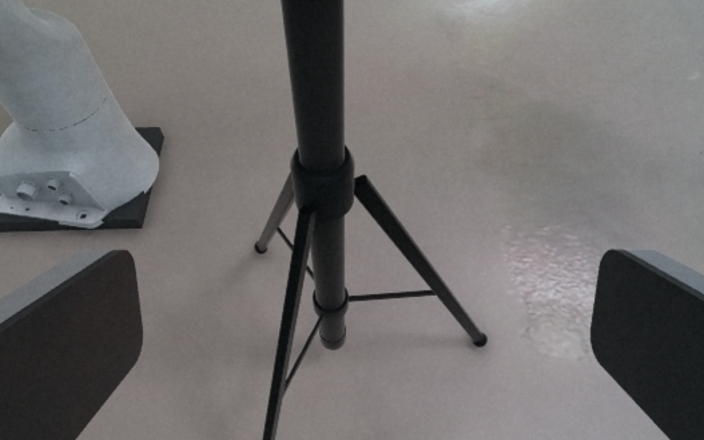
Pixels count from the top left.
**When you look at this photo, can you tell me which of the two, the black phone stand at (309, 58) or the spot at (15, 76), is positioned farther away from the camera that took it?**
The spot at (15, 76)

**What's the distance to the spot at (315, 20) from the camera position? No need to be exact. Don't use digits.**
Nineteen centimetres

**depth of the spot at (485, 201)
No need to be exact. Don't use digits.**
Sixty-nine centimetres

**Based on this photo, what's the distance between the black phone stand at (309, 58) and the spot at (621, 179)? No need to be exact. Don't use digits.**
Sixty-six centimetres

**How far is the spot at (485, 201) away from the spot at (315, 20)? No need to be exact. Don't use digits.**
Fifty-four centimetres

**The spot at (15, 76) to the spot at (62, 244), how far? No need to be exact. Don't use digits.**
Twenty-five centimetres

